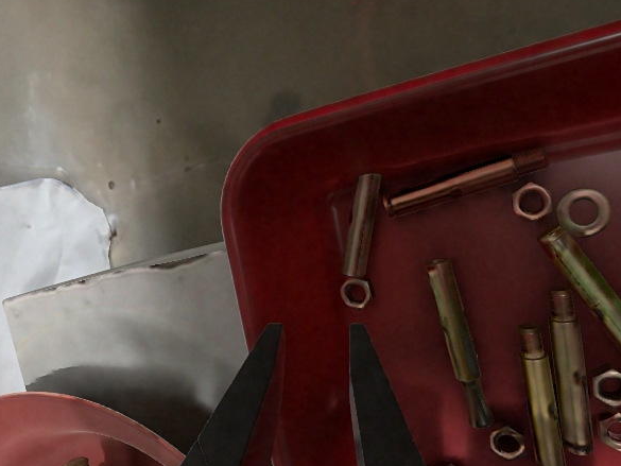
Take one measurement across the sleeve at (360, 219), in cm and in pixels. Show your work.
Physical span ≈ 3.8 cm
Endpoints: (351, 275), (368, 174)
Span in the image = √((368 - 351)² + (275 - 174)²) = 102 px
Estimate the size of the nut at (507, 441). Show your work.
Physical span ≈ 1.4 cm
Endpoints: (506, 419), (509, 461)
Span in the image = √((509 - 506)² + (461 - 419)²) = 42 px
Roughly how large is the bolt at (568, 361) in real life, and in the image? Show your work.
Physical span ≈ 5.6 cm
Endpoints: (559, 286), (580, 455)
Span in the image = √((580 - 559)² + (455 - 286)²) = 170 px
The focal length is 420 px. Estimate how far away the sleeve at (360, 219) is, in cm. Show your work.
Depth = focal length · physical span / span in the image = 420 · 3.8 / 102 = 15.6 cm
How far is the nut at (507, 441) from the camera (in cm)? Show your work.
Depth = focal length · physical span / span in the image = 420 · 1.4 / 42 = 14.0 cm
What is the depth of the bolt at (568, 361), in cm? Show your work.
Depth = focal length · physical span / span in the image = 420 · 5.6 / 170 = 13.8 cm
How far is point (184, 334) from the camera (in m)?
0.20
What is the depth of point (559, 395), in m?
0.14
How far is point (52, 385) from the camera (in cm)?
22.5
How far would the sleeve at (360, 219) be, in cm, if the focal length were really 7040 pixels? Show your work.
Depth = focal length · physical span / span in the image = 7040 · 3.8 / 102 = 262.3 cm
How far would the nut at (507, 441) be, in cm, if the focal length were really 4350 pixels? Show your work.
Depth = focal length · physical span / span in the image = 4350 · 1.4 / 42 = 145.0 cm
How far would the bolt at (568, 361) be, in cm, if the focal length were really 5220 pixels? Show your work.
Depth = focal length · physical span / span in the image = 5220 · 5.6 / 170 = 172.0 cm
